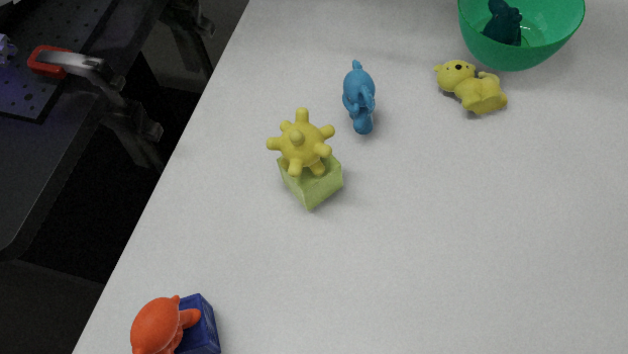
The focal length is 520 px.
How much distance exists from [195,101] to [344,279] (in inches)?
30.78

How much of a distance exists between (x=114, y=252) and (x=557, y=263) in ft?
2.75

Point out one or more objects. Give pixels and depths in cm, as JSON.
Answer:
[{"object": "blue toy", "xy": [355, 98], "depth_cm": 61.2}, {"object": "orange toy", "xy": [165, 324], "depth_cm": 44.6}, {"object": "yellow spiky toy", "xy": [298, 136], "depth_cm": 53.1}]

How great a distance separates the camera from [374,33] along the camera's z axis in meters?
0.75

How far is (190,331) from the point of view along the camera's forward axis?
0.51 m

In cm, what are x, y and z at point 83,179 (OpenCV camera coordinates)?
(-51.2, 0.6, 115.5)

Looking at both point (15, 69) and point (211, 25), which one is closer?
point (15, 69)

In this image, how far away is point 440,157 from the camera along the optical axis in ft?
2.12

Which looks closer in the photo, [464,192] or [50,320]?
[464,192]

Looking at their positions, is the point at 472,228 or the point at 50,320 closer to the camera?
the point at 472,228

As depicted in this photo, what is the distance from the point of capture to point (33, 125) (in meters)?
0.58

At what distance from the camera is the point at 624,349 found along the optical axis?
52.4 cm

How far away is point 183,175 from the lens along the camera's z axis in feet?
2.18

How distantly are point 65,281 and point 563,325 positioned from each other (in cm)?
113.2

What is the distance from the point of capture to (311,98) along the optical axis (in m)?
0.70

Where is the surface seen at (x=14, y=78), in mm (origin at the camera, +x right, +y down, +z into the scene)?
(-348, -114, 603)

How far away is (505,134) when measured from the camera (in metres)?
0.65

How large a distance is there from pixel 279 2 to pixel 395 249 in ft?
1.41
